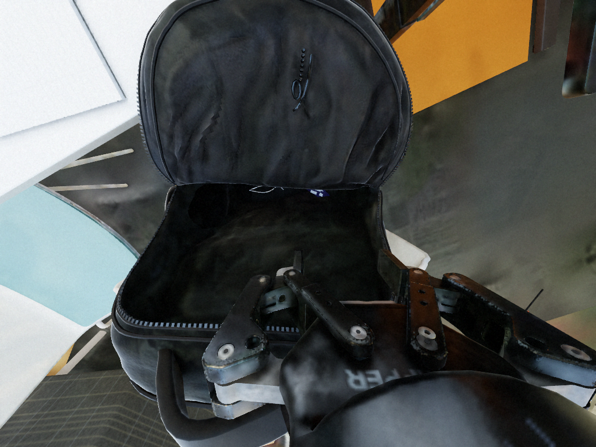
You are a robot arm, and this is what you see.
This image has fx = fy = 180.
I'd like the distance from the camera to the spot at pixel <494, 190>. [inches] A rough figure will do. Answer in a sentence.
From the lens, the spot at pixel <494, 190> is about 41 inches away.
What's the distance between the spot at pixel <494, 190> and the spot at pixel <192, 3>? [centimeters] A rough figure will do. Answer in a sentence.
The Euclidean distance from the spot at pixel <494, 190> to the spot at pixel <192, 3> measures 152 centimeters.
